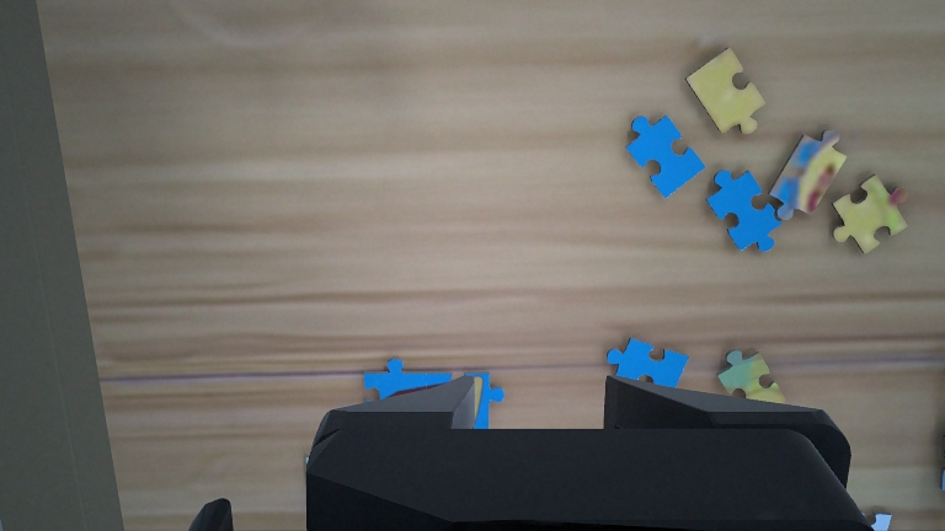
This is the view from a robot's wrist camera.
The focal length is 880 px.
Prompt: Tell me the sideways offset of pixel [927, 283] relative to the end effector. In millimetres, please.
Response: right 128

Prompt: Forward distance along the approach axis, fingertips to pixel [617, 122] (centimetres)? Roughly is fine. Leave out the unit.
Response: 8

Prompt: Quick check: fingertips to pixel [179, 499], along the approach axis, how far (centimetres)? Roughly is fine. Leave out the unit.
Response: 7

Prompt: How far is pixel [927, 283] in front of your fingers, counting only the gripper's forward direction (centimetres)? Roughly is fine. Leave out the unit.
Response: 8

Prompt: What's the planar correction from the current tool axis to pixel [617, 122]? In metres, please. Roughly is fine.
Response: right 0.03, up 0.05

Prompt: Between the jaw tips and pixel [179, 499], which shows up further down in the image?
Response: pixel [179, 499]

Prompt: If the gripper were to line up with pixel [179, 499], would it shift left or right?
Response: left

